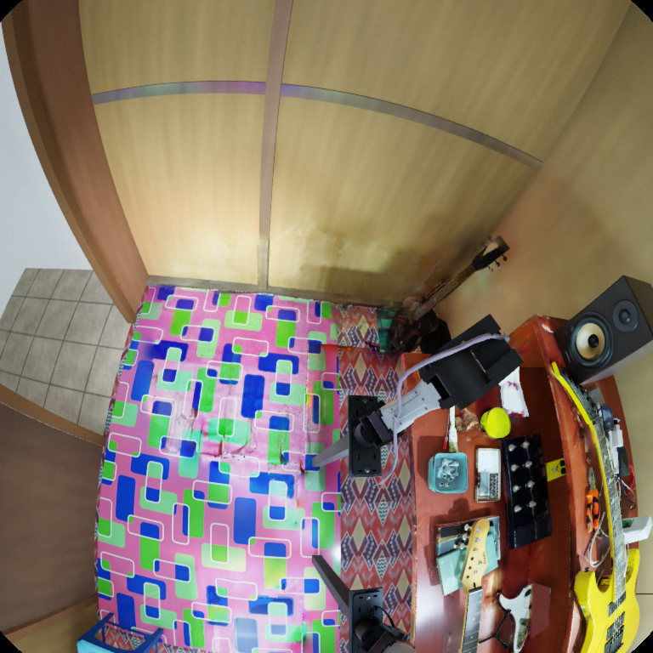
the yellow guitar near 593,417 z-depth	0.50 m
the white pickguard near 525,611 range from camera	0.48 m
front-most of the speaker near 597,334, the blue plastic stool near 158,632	the speaker
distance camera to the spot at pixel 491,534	0.60 m
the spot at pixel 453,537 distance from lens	0.60 m
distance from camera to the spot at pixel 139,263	1.60 m
